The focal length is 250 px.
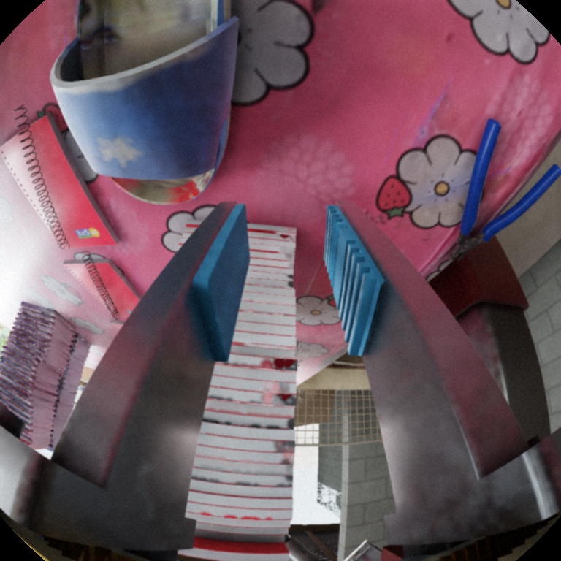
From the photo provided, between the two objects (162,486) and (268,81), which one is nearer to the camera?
(162,486)

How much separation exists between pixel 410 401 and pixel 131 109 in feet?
0.345

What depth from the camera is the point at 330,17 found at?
0.215ft

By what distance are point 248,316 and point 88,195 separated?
15.5 cm

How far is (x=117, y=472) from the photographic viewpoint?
15 mm

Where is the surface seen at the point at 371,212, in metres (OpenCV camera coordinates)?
(0.063, -0.047, 0.162)

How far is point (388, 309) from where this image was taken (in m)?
0.039

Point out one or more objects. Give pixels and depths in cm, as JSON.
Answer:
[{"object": "blue slipper", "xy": [161, 60], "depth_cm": 4.9}, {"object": "blue handled cutters", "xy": [464, 243], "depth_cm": 16.7}]

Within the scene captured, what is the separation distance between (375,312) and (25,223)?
0.324m

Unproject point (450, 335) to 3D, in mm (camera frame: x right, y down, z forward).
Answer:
(22, 7, 27)

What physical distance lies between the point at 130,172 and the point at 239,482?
0.148m

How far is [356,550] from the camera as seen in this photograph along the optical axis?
12.84 inches

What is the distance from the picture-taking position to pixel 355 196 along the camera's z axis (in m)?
0.152

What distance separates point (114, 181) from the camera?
0.123 m

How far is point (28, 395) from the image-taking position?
0.256 meters

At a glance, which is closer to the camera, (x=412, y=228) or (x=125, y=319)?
(x=412, y=228)

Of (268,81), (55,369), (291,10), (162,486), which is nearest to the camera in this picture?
(162,486)

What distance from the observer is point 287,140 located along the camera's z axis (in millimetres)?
123
